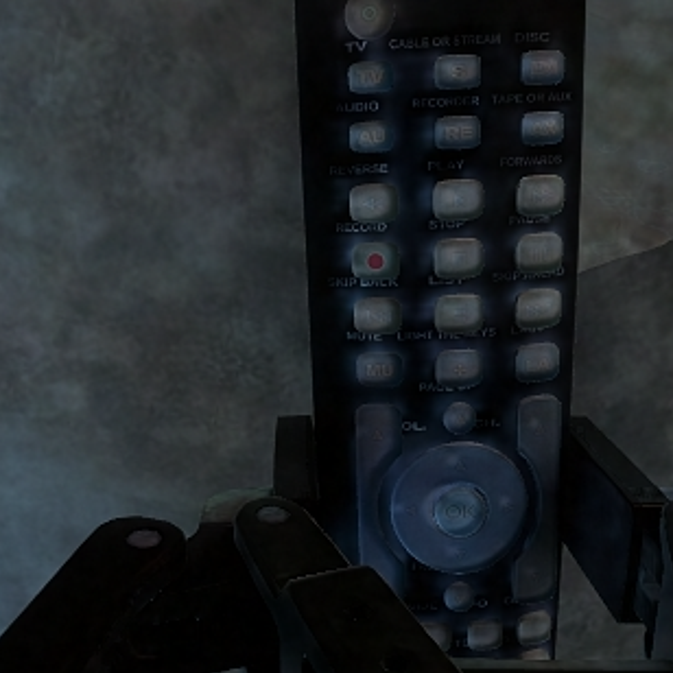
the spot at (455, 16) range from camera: 13.1 cm
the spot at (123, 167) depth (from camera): 17.4 cm
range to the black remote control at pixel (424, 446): 14.9 cm
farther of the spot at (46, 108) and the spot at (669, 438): The spot at (669, 438)
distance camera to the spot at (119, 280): 18.2 cm
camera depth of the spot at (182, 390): 19.2 cm
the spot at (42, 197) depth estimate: 17.4 cm
